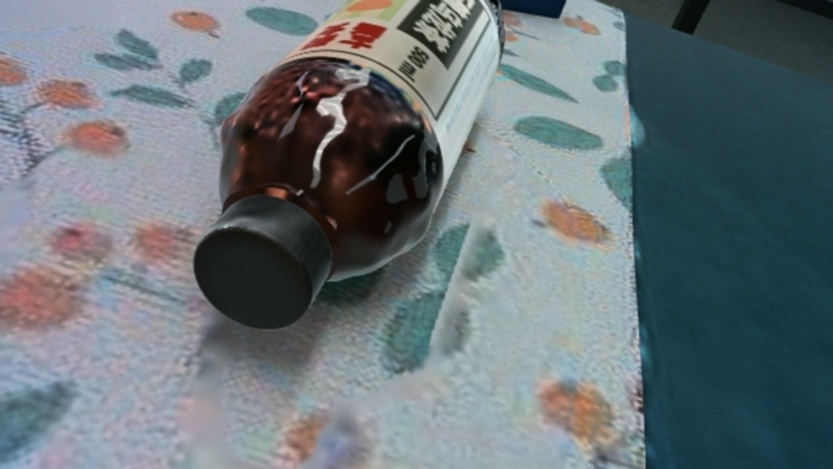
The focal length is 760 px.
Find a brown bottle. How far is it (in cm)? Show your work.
Pixel: (392, 69)
Edges: (262, 76), (456, 160)
Size in pixels = √((456 - 262)² + (160 - 76)²) = 211 px
Real size ≈ 6.1 cm
Depth = focal length × real size / size in pixels = 760 × 6.1 / 211 = 22.0 cm
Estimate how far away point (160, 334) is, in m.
0.199
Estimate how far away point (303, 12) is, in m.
0.391
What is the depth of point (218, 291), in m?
0.180
